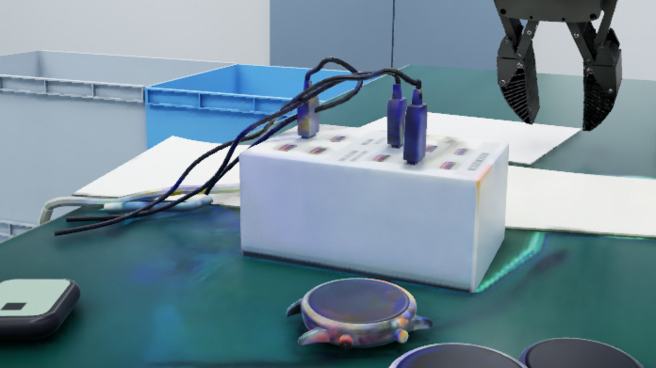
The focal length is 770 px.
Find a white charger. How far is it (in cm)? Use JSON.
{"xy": [443, 202], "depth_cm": 35.8}
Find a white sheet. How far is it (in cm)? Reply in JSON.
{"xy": [636, 197], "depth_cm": 51.8}
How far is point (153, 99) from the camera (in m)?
1.537
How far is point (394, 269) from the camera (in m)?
0.373
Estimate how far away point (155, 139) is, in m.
1.553
